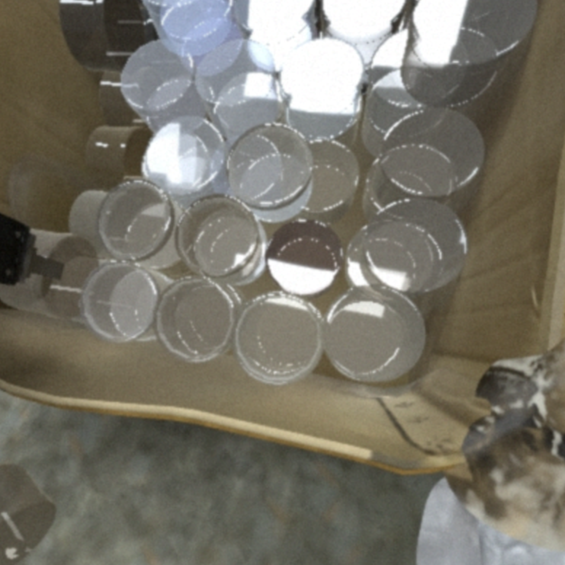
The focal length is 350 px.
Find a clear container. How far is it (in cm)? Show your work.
Pixel: (463, 12)
Endpoints: (416, 0), (506, 63)
Size in pixels = sqrt((506 - 416)^2 + (63 - 0)^2) = 110 px
Physical size: about 9.5 cm
Depth = focal length * physical size / size in pixels = 350 * 9.5 / 110 = 30.2 cm
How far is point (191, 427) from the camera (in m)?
0.44
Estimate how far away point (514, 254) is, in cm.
23.7
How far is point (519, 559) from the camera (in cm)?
22.3
